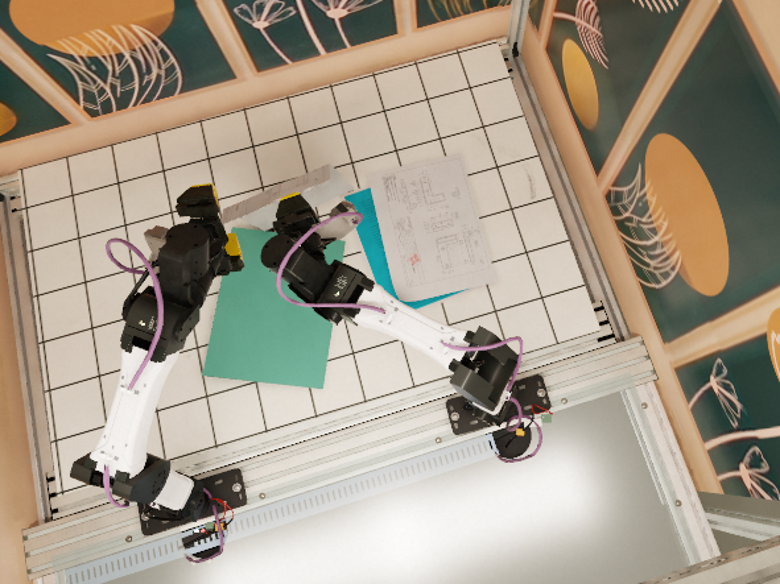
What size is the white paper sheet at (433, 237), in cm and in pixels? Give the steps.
Real size ≈ 29.4 cm
Endpoints: (415, 163), (447, 293)
Apparent size = √((447 − 415)² + (293 − 163)²) = 134 px
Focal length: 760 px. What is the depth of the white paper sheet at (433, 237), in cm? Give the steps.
Depth = focal length × real size ÷ apparent size = 760 × 29.4 ÷ 134 = 166.7 cm
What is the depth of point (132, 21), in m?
1.344
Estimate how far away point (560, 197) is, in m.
1.693
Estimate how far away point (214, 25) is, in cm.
142.5
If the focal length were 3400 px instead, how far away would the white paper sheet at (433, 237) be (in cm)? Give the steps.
Depth = focal length × real size ÷ apparent size = 3400 × 29.4 ÷ 134 = 746.0 cm
